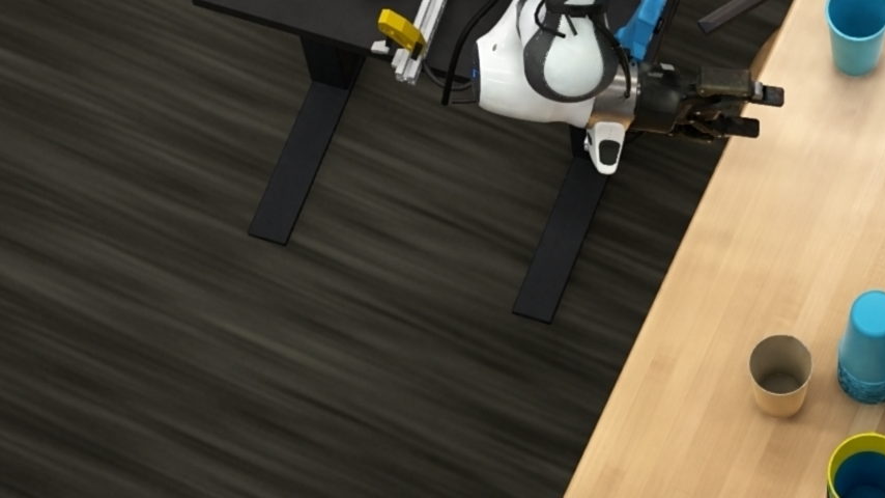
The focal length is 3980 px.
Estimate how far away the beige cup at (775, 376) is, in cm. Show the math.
Real size ≈ 6.9 cm
Edge pixels: (750, 376), (811, 376)
Size in pixels = 811 − 750 = 61 px
Depth = focal length × real size / size in pixels = 3980 × 6.9 / 61 = 450.2 cm
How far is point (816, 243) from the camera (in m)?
4.571
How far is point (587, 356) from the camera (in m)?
5.612
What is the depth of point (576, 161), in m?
5.709
